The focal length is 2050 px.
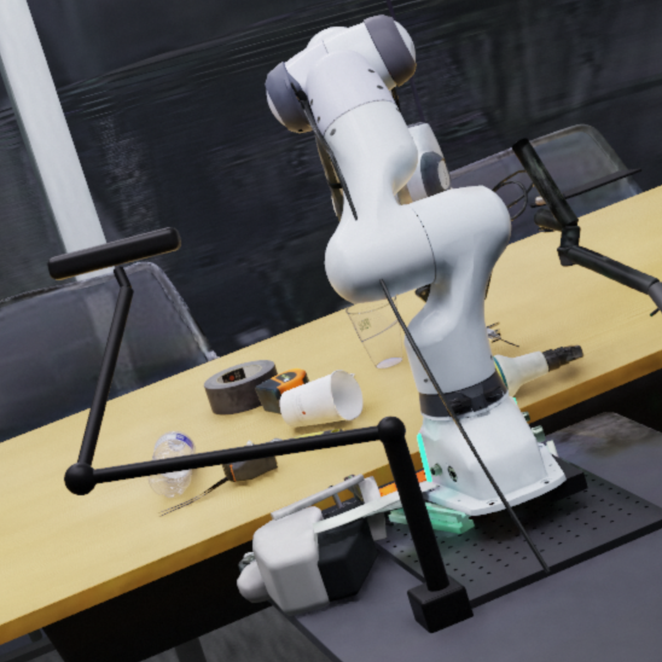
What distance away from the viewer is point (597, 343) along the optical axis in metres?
3.258

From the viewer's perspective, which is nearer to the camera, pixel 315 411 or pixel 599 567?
pixel 599 567

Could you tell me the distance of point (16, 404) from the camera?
381.6 cm

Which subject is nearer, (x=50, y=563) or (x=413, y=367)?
(x=413, y=367)

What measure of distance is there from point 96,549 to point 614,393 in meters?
1.337

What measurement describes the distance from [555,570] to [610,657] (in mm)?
274

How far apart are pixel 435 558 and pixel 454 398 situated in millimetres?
289

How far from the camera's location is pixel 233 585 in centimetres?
347.8

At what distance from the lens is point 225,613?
3.461 m

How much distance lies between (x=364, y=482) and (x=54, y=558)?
1.710 ft

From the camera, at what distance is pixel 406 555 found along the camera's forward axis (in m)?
2.726

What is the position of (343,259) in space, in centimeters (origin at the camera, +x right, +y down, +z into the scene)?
(1.6, -9.3, 265.3)

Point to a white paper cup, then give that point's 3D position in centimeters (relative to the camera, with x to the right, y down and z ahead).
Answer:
[340, 385], at (1.5, 8.8, 329.4)

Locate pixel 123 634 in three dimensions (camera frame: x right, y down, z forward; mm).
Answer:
(-347, 508, 3420)

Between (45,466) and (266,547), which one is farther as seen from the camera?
(45,466)

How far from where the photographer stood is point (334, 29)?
2979 mm

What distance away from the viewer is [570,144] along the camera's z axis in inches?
164.53

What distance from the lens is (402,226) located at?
2664mm
